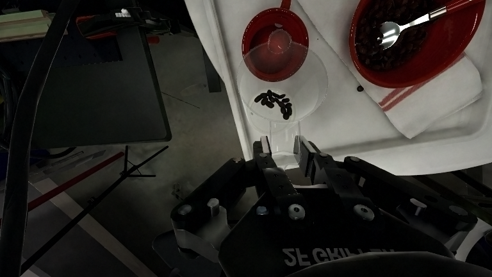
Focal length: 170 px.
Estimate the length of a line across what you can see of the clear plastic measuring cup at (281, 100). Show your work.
True size ≈ 8.8 cm
Edges: (249, 121), (327, 71)
Size in pixels = √((327 − 249)² + (121 − 71)²) = 93 px
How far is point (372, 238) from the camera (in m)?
0.063
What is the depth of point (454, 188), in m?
1.232
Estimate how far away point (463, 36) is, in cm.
24.0
